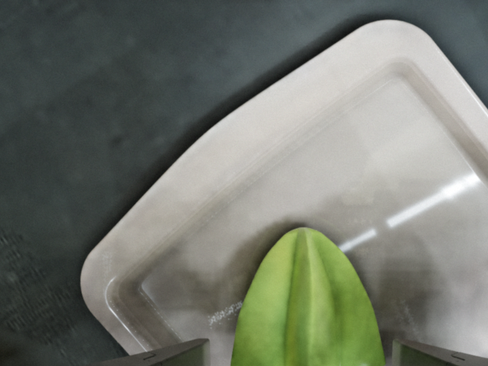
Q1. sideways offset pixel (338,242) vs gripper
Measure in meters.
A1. right 0.014 meters

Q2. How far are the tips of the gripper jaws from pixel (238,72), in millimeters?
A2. 96 millimeters

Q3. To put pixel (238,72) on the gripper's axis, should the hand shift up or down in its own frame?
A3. up

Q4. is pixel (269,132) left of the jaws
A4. yes

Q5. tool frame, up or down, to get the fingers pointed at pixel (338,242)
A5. up

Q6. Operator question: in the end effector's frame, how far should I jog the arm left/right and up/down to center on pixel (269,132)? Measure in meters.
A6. left 0.011 meters, up 0.071 meters

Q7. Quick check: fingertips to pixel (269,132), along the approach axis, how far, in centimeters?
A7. 1.2 centimeters

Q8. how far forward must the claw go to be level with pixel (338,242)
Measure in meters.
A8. 0.022 meters

